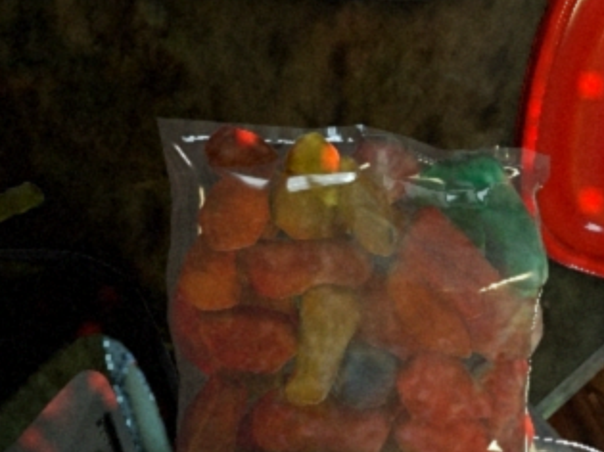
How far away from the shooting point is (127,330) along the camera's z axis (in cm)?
25.7

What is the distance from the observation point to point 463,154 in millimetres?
107

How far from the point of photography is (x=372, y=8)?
22.2 centimetres

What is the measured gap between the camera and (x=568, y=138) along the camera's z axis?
218mm

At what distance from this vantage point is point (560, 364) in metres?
0.258

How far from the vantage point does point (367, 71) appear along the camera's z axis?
23.0cm

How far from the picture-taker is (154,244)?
0.276m

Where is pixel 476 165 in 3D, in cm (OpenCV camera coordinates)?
(3.8, -1.3, 10.5)

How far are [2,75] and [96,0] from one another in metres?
0.056

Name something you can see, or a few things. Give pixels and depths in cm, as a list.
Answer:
- loose gummy candy [25, 192]: 27.0 cm

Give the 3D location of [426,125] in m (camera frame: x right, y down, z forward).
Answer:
(0.060, -0.046, 0.232)

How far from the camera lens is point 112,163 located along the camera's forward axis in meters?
0.266

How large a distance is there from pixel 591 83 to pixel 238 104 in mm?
156
